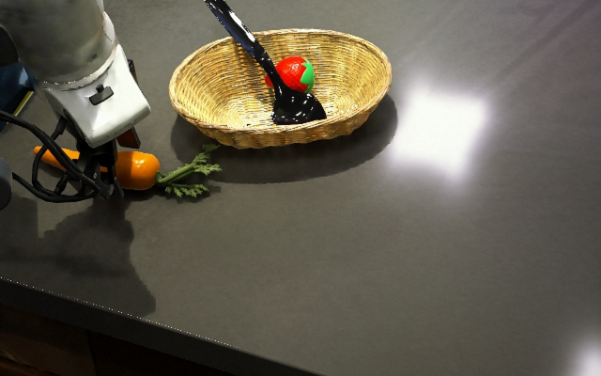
The red strawberry at x=293, y=77 has a depth from the camera of 1.8 metres.
The depth of the black spoon at x=300, y=105 is 1.8 metres.
A straight line from the black spoon at x=300, y=105 to the orange carrot at x=144, y=177 would be 0.2 metres long.
The camera sees the spot at x=462, y=307 at a depth of 1.6 metres.
